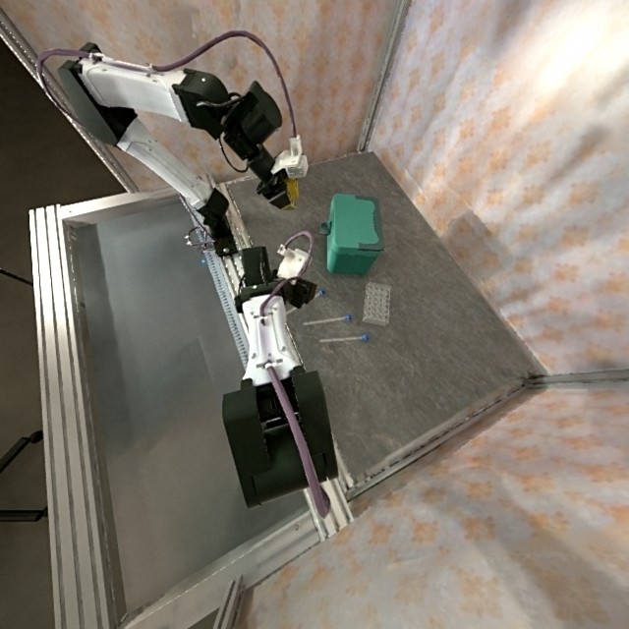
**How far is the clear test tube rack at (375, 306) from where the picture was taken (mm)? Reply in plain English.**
From where the picture was taken, the clear test tube rack at (375, 306) is about 719 millimeters away.

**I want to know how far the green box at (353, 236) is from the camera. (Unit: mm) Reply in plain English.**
From the look of it, the green box at (353, 236) is 627 millimeters from the camera.

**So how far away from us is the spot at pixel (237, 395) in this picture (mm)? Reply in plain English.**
In camera coordinates, the spot at pixel (237, 395) has a depth of 193 millimeters.

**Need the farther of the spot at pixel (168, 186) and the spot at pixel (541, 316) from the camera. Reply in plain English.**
Of the spot at pixel (168, 186) and the spot at pixel (541, 316), the more remote from the camera is the spot at pixel (168, 186).

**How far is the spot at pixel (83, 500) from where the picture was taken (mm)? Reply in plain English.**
The spot at pixel (83, 500) appears at a camera distance of 488 millimeters.

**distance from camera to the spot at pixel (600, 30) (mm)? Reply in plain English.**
The depth of the spot at pixel (600, 30) is 398 millimeters.

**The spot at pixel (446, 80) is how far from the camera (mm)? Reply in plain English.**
From the lens, the spot at pixel (446, 80) is about 645 millimeters away.

